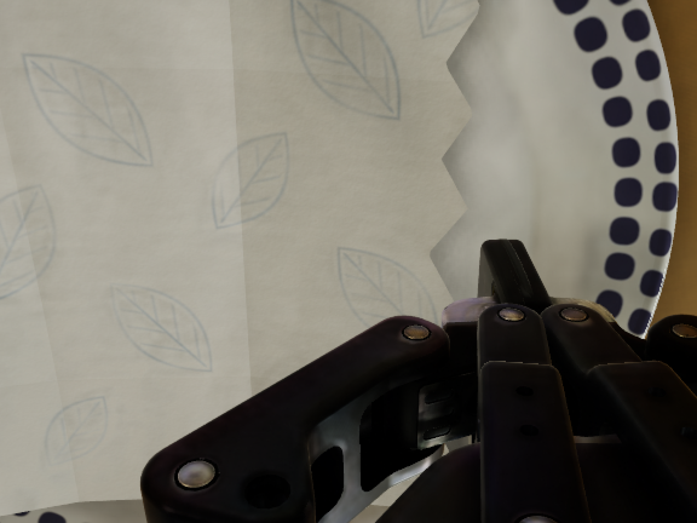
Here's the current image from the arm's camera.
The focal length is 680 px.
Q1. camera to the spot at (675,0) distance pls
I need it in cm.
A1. 17.3

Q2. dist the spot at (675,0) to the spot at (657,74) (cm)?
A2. 2.5

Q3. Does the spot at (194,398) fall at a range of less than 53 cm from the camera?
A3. Yes.

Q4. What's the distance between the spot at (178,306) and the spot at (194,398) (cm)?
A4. 3.4

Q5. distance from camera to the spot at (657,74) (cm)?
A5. 16.5

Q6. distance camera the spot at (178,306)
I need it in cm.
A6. 20.7

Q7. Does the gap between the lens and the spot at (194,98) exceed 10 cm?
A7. Yes.

